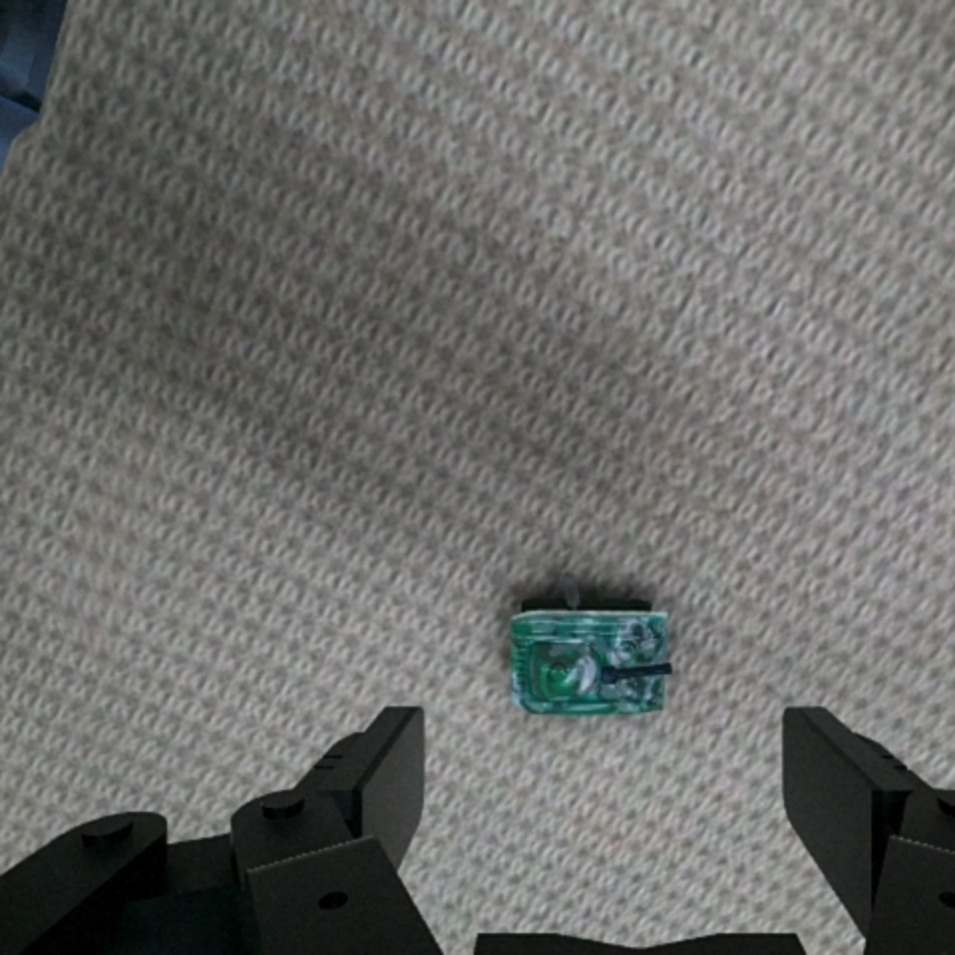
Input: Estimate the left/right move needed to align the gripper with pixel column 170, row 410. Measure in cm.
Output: Just about 13.3cm left.
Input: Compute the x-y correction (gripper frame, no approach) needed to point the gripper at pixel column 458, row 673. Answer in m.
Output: Move the gripper 0.046m left and 0.014m down.
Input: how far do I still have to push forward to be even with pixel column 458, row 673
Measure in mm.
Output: 100mm or so.
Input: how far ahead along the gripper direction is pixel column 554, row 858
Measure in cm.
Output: Around 11.7cm forward.
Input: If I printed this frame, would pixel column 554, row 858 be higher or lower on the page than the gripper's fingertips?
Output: In the frame, pixel column 554, row 858 appears lower than the gripper's fingertips.
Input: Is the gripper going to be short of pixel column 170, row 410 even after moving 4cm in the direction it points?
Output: yes
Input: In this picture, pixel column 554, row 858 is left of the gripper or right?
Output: I'd say left.
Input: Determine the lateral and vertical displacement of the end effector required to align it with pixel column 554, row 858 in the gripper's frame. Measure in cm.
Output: It's 1.3cm left and 8.8cm down in the gripper's frame.
